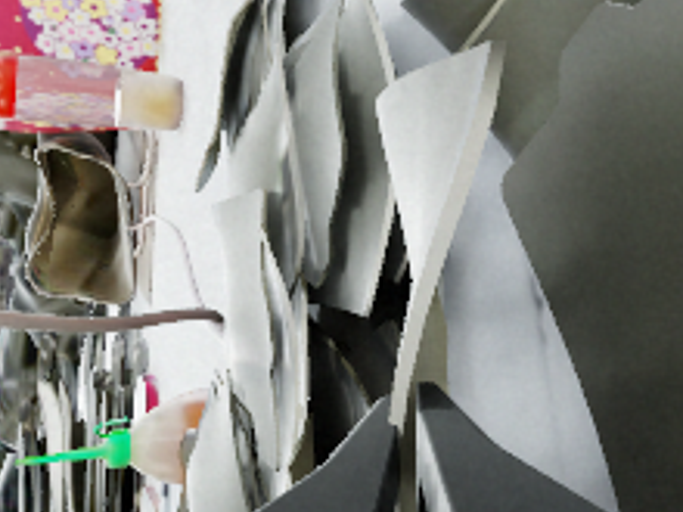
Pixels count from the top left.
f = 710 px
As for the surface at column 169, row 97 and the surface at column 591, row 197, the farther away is the surface at column 169, row 97.
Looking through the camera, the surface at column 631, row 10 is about 16.4 cm away.
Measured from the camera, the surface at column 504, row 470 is 6.9 cm away.
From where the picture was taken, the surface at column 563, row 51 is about 19.1 cm away.
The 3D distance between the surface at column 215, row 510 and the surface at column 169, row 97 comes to 49.5 cm.
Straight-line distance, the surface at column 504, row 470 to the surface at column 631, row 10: 13.6 cm.
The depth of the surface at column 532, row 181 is 21.7 cm.
